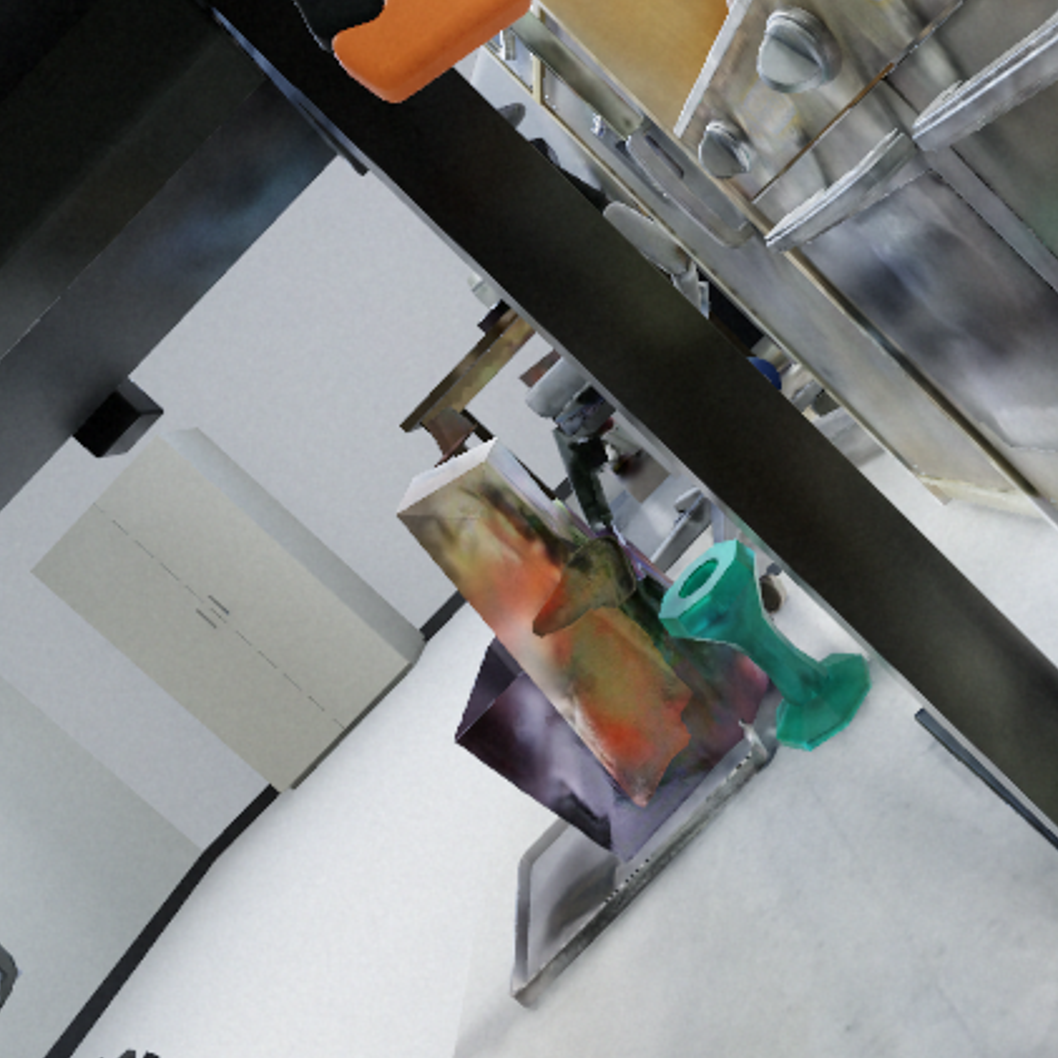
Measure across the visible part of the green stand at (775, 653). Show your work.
True size ≈ 24.5 cm
Edge pixels: (687, 565), (847, 725)
Apparent size = sqrt((847 - 687)^2 + (725 - 565)^2) = 226 px
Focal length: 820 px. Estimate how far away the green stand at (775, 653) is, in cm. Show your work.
Depth = focal length * true size / apparent size = 820 * 24.5 / 226 = 88.9 cm
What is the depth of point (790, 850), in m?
0.802
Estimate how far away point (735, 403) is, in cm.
37.3
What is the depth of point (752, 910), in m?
0.778
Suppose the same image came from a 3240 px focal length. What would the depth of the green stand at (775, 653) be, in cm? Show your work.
Depth = focal length * true size / apparent size = 3240 * 24.5 / 226 = 351.2 cm
